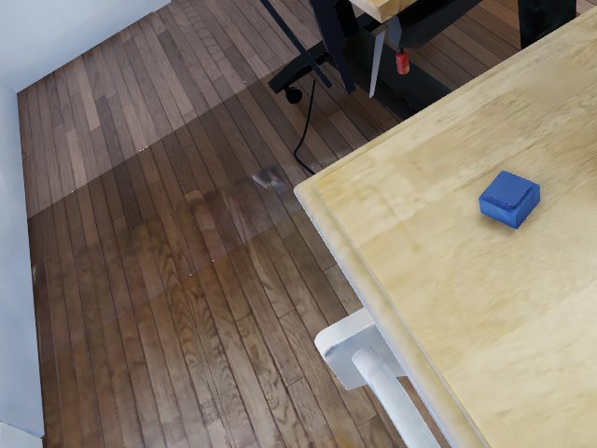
depth order the blue building block at pixel (x=510, y=199) vs the surface at (x=322, y=395) - farther = surface at (x=322, y=395)
range offset the surface at (x=256, y=135) behind the surface at (x=256, y=362) (feet) = 1.8
depth offset the surface at (x=234, y=150) relative to the surface at (x=485, y=158) (feet) = 5.2
depth reading for the surface at (x=55, y=325) (feet) = 6.1
